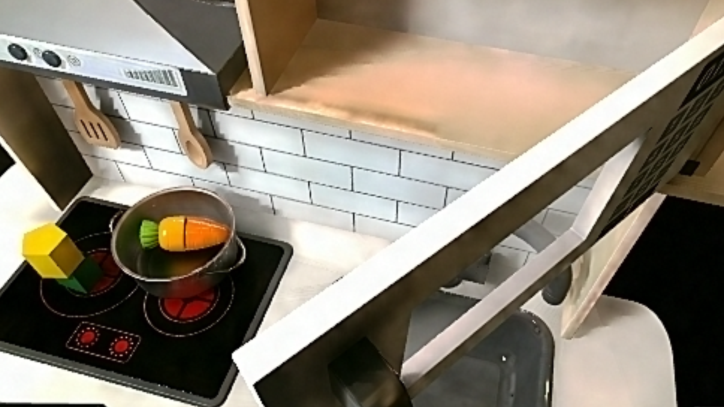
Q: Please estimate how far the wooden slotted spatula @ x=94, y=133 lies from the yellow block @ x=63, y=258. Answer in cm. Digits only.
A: 13.7
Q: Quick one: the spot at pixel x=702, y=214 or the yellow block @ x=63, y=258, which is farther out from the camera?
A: spot at pixel x=702, y=214
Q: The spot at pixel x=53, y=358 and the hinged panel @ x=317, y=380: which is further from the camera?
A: spot at pixel x=53, y=358
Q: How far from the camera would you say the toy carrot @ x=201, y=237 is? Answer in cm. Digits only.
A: 57.8
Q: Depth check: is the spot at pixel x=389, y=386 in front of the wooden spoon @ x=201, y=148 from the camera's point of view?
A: yep
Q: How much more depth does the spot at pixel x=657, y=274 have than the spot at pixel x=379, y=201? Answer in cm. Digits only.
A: 64.2
